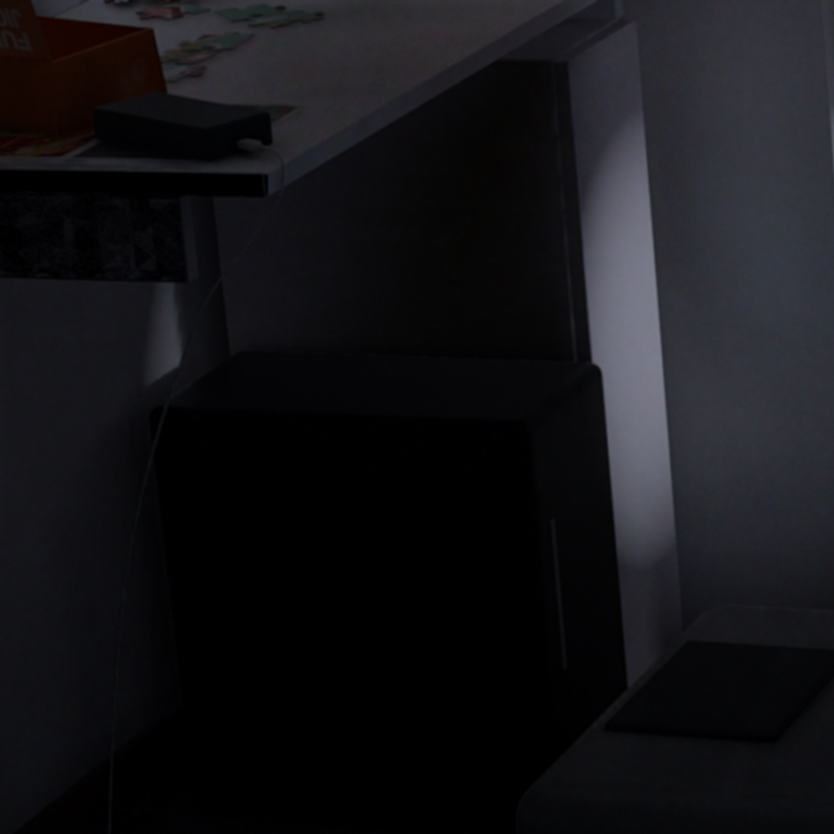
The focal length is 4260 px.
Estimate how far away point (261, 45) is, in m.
3.52
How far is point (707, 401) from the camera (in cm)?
401.9
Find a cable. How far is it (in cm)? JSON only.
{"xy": [248, 144], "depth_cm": 313.1}
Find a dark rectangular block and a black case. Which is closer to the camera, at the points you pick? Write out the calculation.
Dark rectangular block: at (170, 123), depth: about 315.0 cm
Black case: at (315, 618), depth: about 380.4 cm
Depths: 315.0 < 380.4
Closer: dark rectangular block
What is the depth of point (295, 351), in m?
3.97
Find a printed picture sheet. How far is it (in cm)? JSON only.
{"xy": [85, 146], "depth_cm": 320.8}
